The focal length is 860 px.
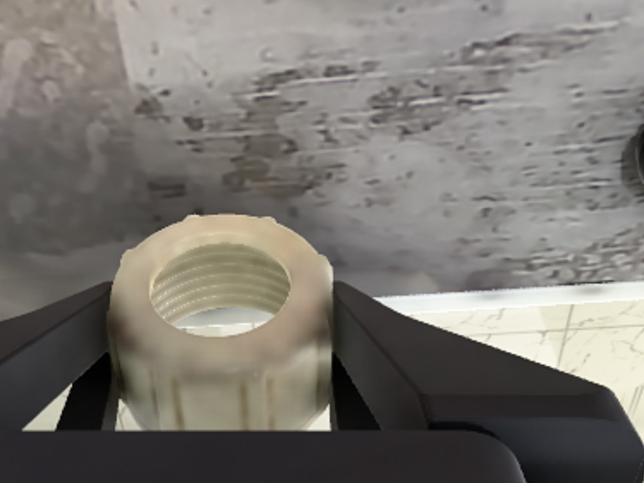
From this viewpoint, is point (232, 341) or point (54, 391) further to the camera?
point (232, 341)

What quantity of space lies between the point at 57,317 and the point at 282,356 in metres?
0.04

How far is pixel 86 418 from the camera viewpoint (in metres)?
0.14

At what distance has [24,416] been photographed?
0.10m

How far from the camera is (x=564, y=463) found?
80 mm

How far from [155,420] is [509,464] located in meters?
0.08

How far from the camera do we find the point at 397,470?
72 mm

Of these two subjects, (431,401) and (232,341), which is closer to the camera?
(431,401)

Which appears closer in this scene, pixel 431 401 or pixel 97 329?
pixel 431 401

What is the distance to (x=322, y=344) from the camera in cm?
13.8

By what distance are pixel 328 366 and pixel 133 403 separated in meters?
0.03

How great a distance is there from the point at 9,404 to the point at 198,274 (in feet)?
0.23

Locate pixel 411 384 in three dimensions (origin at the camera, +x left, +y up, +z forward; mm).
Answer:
(-9, -14, 84)

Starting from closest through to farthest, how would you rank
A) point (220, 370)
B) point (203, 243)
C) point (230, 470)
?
point (230, 470) < point (220, 370) < point (203, 243)

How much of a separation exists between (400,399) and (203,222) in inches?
2.82

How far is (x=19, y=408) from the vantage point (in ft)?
0.32

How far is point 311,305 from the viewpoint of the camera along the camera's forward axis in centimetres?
13.7

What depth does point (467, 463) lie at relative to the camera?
0.236 feet

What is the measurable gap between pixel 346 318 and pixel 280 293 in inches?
1.54

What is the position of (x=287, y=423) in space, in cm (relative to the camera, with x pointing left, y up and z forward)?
(0.6, -3.0, 14.2)

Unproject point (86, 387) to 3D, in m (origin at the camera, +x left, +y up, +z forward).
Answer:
(0.039, -0.024, 0.140)

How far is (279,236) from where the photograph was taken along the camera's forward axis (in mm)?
149

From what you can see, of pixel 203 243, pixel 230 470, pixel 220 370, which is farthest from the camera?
pixel 203 243
